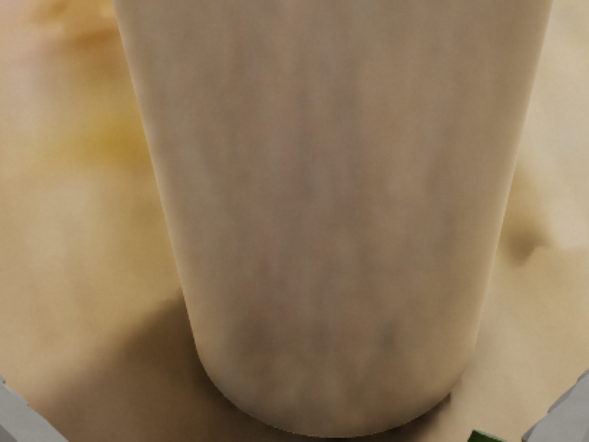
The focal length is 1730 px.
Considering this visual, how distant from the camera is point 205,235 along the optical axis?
1.054ft

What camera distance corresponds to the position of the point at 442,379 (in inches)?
14.15

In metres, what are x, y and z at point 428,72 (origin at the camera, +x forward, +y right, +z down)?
(0.276, 0.021, -0.024)

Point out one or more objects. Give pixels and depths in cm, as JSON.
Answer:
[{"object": "white cup", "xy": [390, 160], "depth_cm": 29.1}]

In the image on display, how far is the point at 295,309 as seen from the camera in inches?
12.82

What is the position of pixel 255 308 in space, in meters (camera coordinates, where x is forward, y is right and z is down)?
(0.330, -0.007, 0.017)

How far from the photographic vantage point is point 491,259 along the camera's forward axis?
0.34m

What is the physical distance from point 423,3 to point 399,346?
0.10m

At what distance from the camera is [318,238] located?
1.007ft

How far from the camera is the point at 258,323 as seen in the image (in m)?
0.33

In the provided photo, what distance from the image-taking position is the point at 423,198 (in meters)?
0.30

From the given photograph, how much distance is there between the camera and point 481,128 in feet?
0.97
